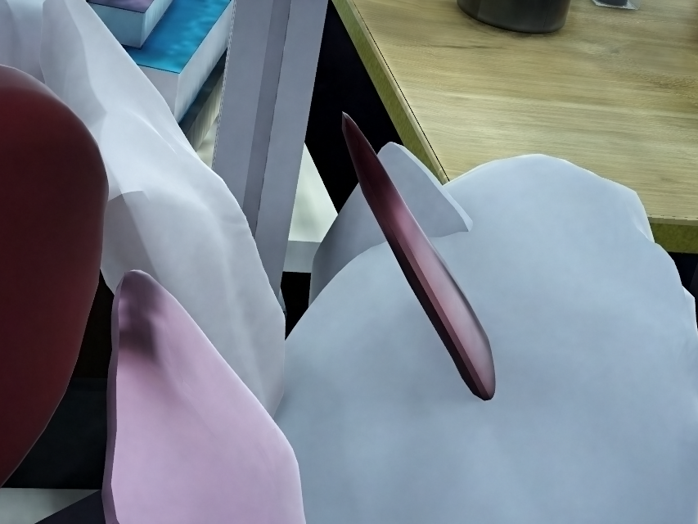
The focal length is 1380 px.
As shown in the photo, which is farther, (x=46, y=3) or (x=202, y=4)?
(x=202, y=4)

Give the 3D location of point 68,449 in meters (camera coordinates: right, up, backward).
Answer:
(-0.217, -0.144, -1.064)

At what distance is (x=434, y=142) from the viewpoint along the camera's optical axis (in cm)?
78.9

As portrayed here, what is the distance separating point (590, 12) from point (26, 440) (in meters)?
0.864

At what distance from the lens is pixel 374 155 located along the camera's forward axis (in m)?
0.395

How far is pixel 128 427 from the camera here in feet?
0.982

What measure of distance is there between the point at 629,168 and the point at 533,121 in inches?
2.81

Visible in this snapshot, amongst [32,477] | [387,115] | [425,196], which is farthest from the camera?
[387,115]

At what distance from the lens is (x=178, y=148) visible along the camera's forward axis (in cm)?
48.8

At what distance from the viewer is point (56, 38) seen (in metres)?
0.519

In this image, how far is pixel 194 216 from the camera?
43.7cm

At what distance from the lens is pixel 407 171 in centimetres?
59.8

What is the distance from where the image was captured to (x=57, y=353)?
28.0 centimetres

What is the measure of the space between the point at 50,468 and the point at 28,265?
0.837m

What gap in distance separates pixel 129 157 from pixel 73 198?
0.135 m

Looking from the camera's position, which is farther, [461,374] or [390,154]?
[390,154]

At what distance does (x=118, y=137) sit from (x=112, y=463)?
0.554ft

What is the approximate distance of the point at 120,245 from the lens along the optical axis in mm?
397

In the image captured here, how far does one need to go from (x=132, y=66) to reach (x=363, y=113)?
5.009 feet

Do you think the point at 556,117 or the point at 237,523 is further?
the point at 556,117

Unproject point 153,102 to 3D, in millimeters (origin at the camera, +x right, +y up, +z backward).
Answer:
(-74, 60, -518)

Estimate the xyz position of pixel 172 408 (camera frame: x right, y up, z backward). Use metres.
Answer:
(-0.042, -0.034, -0.324)

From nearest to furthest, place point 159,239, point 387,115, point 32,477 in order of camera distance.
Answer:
point 159,239 → point 32,477 → point 387,115
